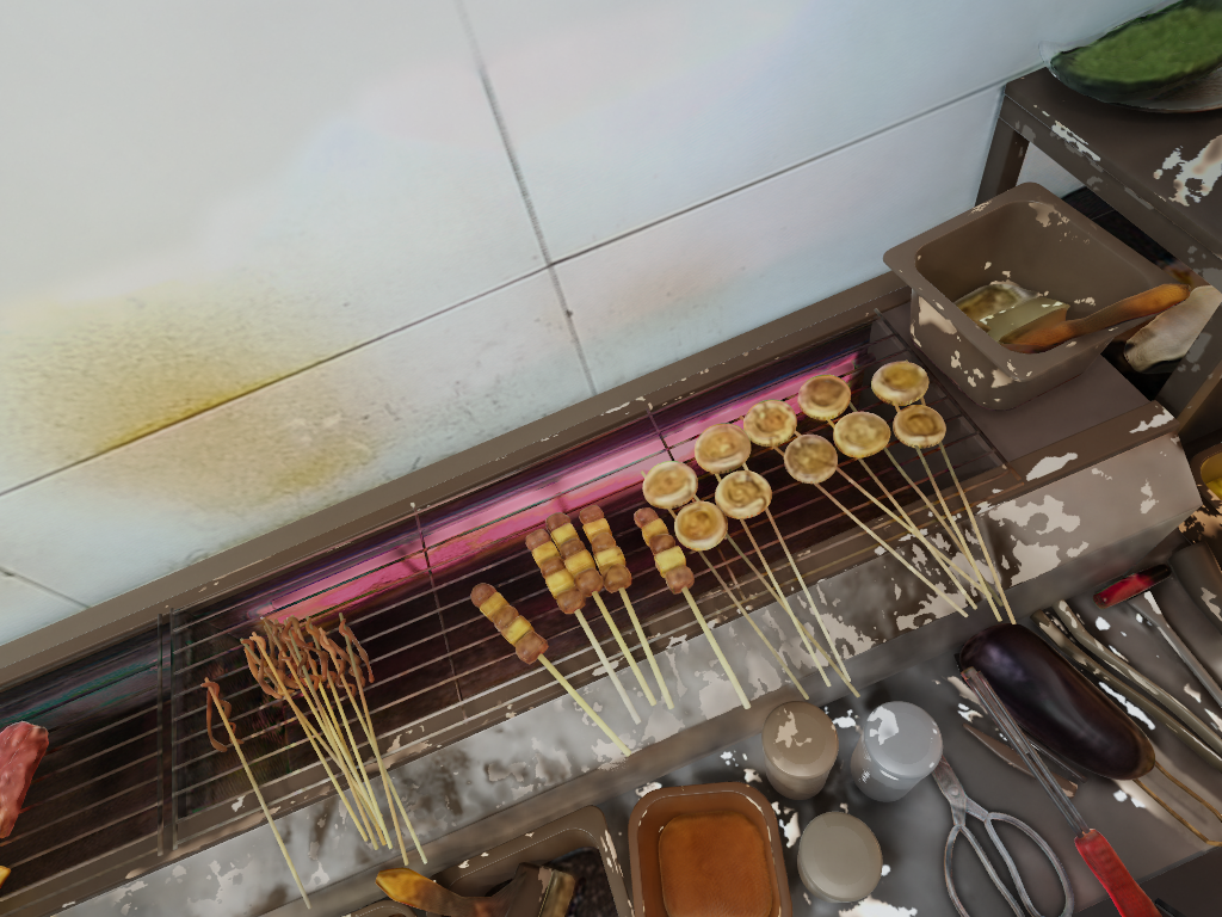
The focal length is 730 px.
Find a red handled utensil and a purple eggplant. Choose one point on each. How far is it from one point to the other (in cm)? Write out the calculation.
Red handled utensil: pixel (1108, 859), depth ≈ 57.9 cm
Purple eggplant: pixel (1011, 656), depth ≈ 70.5 cm
Gap in the image plane ≈ 12.7 cm
Depth gap = 70.5 - 57.9 = 12.6 cm
Total distance = sqrt(gap in the image plane^2 + depth gap^2) = sqrt(12.7^2 + 12.6^2) = 17.9 cm
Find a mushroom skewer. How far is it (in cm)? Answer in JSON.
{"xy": [903, 380], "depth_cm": 64.6}
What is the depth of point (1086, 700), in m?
0.670
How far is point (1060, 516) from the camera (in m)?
0.616
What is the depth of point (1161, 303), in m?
0.481
